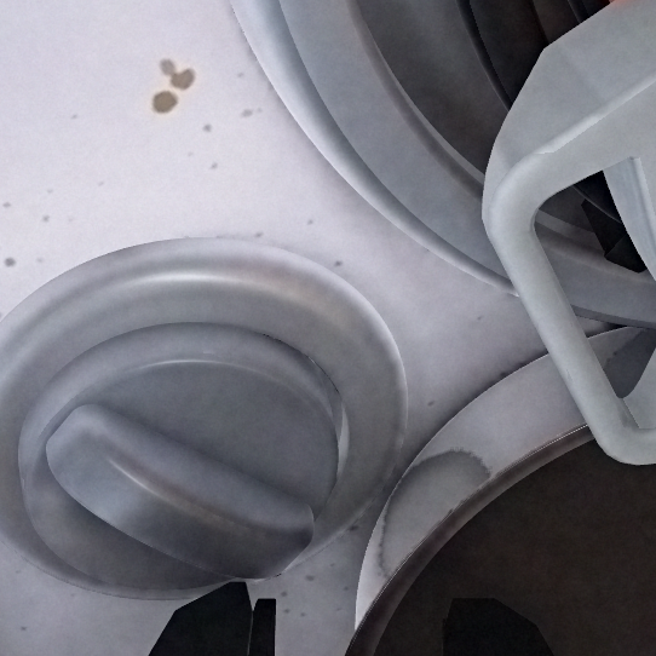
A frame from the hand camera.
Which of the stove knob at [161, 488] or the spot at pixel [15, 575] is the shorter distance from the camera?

the stove knob at [161, 488]

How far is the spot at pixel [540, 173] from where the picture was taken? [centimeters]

8.7 cm

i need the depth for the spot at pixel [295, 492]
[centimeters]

16.7 cm

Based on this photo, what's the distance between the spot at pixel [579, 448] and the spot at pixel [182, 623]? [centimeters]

5.7 cm

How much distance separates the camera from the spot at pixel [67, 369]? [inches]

6.2 in

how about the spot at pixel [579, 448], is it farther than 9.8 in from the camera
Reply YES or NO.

NO

